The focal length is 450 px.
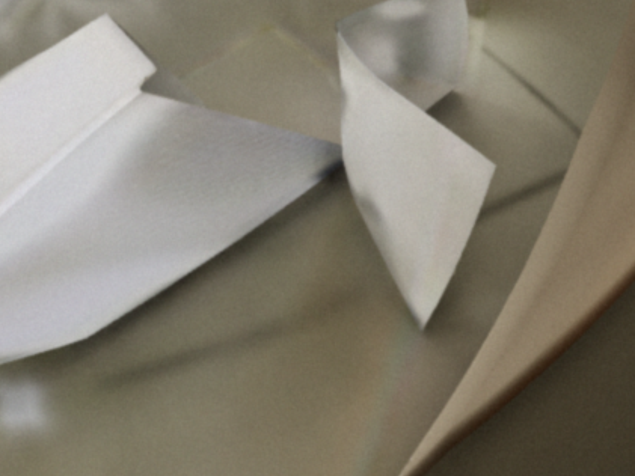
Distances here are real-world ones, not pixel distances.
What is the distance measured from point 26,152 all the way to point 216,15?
154 mm

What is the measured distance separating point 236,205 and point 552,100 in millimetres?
114

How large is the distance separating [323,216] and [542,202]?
6.0 centimetres

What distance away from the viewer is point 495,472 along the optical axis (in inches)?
2.98

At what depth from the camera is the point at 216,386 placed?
0.092m

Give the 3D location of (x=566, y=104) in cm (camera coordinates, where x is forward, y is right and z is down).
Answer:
(13.6, 8.7, -4.4)

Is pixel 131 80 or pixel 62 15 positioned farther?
pixel 62 15

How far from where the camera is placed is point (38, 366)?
95 millimetres

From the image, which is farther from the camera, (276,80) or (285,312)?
(276,80)

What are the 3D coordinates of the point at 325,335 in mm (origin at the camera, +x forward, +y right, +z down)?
(98, 2, 21)

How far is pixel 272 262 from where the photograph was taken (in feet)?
0.360

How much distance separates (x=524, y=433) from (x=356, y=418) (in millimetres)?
34

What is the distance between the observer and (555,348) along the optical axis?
0.086m

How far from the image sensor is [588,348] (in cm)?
8.8

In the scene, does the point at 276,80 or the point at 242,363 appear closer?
the point at 242,363

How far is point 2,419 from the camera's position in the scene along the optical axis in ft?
0.285

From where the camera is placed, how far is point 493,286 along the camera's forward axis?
0.100 metres
